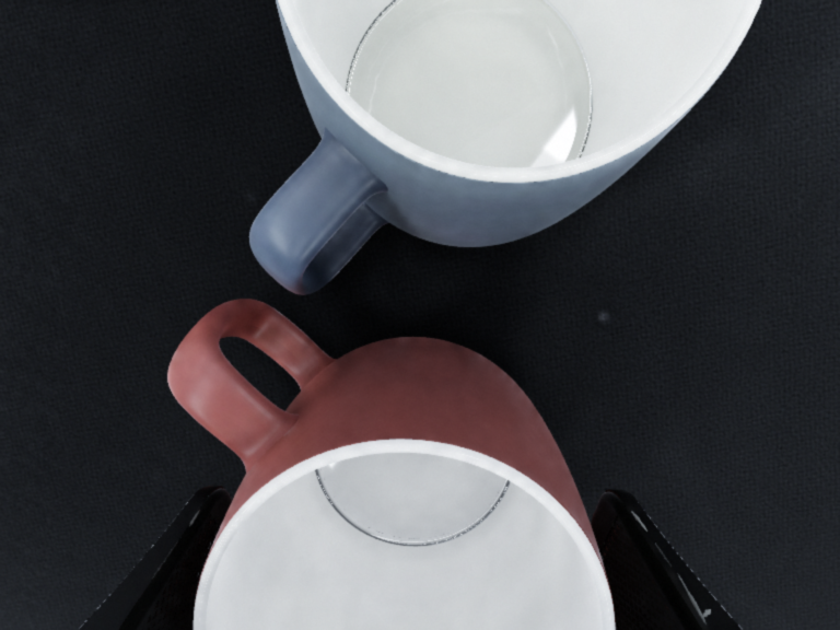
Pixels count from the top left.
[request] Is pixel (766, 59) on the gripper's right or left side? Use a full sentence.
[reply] From the hand's current position, pixel (766, 59) is to the right.
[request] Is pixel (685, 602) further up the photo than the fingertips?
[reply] No.
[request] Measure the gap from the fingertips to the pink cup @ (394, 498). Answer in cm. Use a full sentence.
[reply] The distance from the fingertips to the pink cup @ (394, 498) is 5.3 centimetres.
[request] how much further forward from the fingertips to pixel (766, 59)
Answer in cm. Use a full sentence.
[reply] The approach-axis offset between the TCP and pixel (766, 59) is 10.9 centimetres.
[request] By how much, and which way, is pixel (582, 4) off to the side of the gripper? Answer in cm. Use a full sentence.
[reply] The left/right displacement of pixel (582, 4) relative to the tool tip is 5.1 centimetres to the right.
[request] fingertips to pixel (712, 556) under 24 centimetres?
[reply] yes
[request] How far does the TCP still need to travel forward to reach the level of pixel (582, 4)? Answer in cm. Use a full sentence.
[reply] Looking down the gripper's axis, the fingertips are behind pixel (582, 4) by 9.2 centimetres.
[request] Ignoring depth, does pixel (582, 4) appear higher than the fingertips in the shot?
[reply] Yes.
